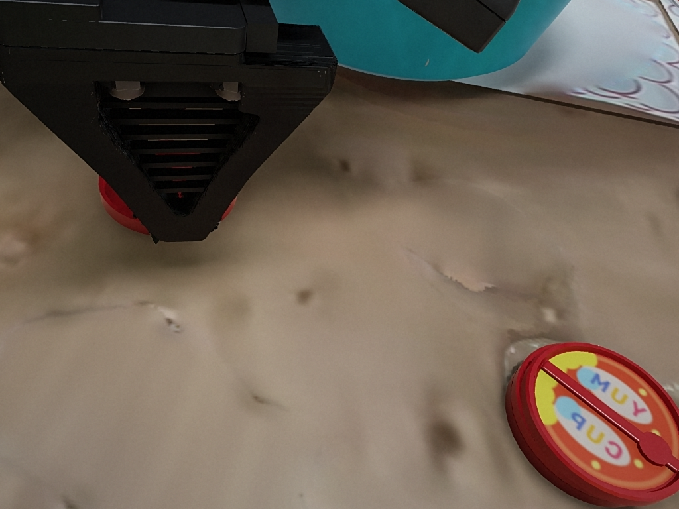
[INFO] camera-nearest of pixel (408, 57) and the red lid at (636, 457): The red lid at (636, 457).
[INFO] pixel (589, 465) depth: 15 cm.
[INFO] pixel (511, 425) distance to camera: 16 cm.
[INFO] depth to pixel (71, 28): 10 cm.
